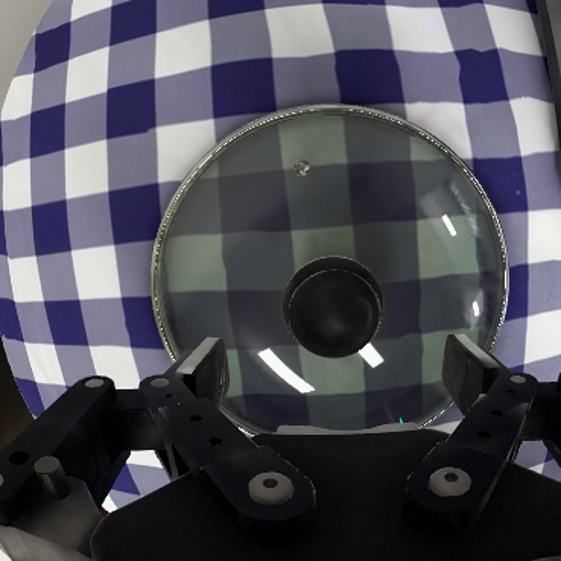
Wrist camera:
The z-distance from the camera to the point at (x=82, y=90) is 0.230 m.
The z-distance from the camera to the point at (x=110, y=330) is 0.263 m.
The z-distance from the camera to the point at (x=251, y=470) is 0.050 m.
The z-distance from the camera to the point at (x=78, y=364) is 0.275 m.
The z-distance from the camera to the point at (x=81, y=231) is 0.251 m.
